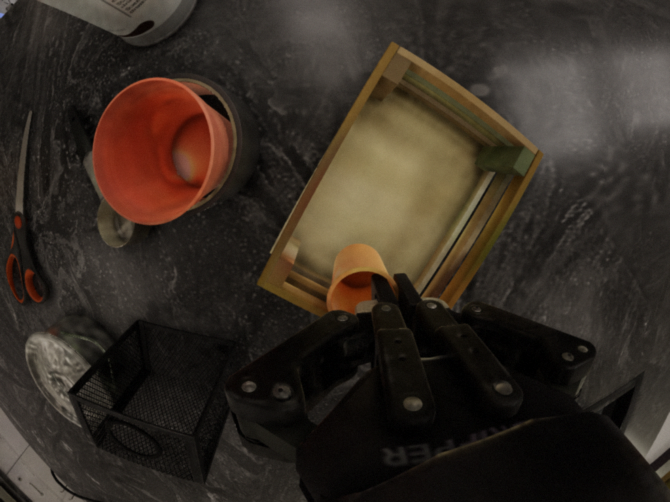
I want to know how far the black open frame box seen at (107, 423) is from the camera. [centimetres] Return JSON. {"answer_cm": 15}
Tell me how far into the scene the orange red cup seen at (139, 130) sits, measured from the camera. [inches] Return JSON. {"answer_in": 7}
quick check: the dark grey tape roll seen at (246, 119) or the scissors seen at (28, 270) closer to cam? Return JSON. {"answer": "dark grey tape roll"}
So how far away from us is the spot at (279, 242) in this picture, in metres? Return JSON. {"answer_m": 0.17}
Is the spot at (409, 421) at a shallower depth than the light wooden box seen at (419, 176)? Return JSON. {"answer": true}
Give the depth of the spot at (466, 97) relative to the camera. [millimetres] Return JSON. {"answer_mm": 151}
